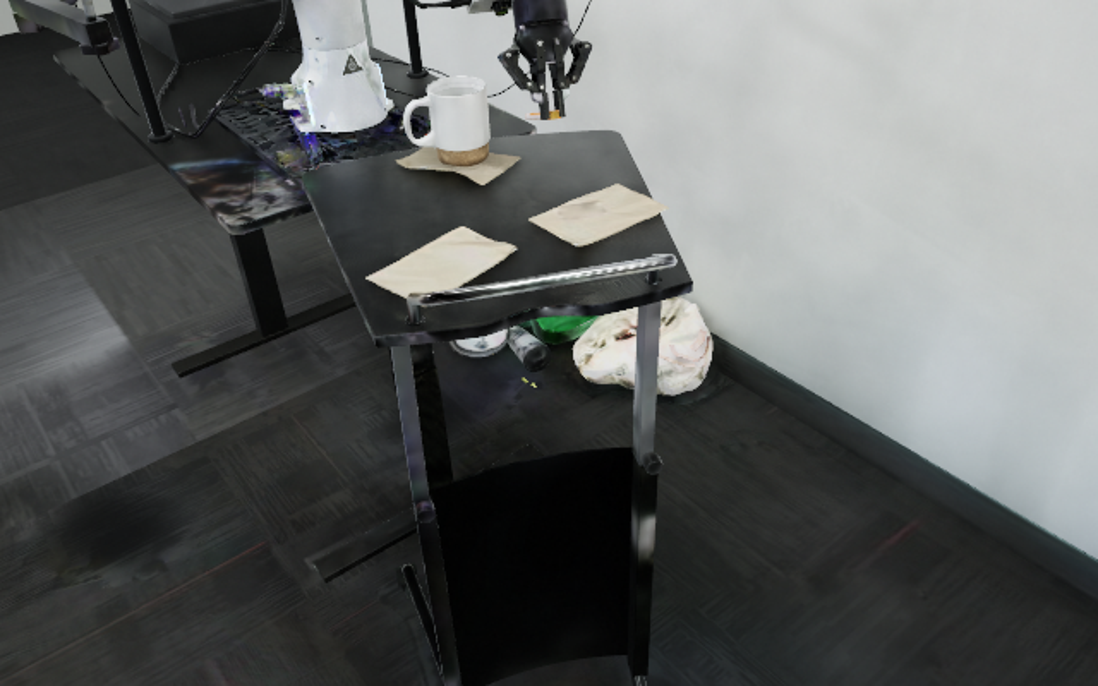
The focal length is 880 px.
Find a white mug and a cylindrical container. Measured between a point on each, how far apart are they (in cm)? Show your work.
White mug: pixel (455, 108), depth ≈ 126.7 cm
Cylindrical container: pixel (530, 354), depth ≈ 258.6 cm
Gap across the image ≈ 37.9 cm
Depth gap = 258.6 - 126.7 = 131.9 cm
Total distance = sqrt(gap across the image^2 + depth gap^2) = sqrt(37.9^2 + 131.9^2) = 137.2 cm
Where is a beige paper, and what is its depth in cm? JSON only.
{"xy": [446, 256], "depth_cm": 111.4}
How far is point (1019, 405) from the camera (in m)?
1.77
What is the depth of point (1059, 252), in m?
1.59
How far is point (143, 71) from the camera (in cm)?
158.9
